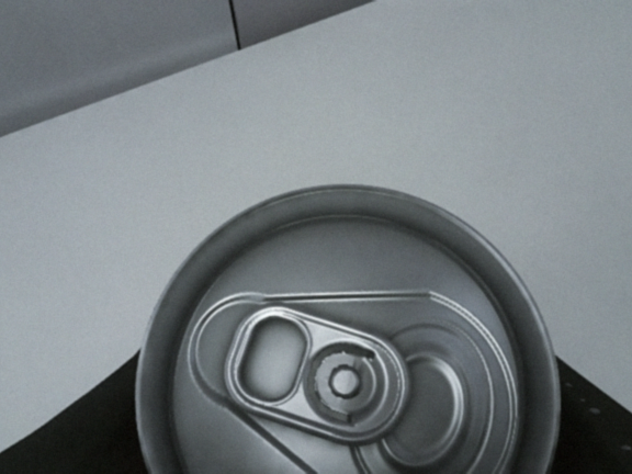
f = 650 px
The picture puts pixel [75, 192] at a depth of 9.7 inches.
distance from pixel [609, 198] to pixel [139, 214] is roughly 6.9 inches
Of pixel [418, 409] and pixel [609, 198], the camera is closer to pixel [418, 409].
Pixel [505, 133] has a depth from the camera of 9.9 inches.
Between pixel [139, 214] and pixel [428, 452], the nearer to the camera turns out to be pixel [428, 452].
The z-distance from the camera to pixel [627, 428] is 3.4 inches.
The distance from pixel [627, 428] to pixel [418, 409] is 1.1 inches.
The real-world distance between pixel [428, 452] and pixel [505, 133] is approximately 7.6 inches.
